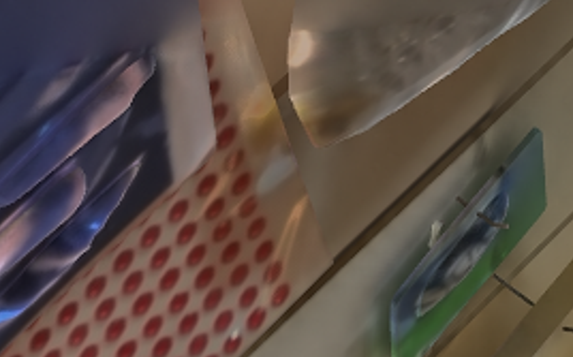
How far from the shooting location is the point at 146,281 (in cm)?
46.0

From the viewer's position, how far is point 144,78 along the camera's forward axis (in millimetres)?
396

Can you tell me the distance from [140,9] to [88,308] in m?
0.079

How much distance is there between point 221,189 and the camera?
18.14 inches

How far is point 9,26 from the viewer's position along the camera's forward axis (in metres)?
0.364

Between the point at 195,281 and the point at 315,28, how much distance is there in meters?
0.072

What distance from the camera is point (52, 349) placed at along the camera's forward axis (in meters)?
0.449

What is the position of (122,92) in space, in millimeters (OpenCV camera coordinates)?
(-26, -14, 392)

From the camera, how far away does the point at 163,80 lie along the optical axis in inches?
16.20

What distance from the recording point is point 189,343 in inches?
18.90

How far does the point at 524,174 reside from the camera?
0.635 m

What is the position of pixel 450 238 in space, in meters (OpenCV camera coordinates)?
(0.042, 0.015, 0.619)
